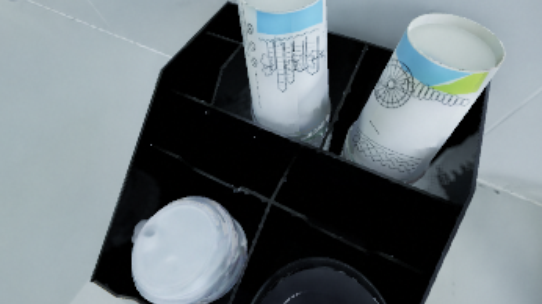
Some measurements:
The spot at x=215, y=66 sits 271 millimetres from the camera.
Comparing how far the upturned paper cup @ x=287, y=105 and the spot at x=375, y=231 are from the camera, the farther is the spot at x=375, y=231.
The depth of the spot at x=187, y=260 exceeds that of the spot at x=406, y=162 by 36 millimetres.
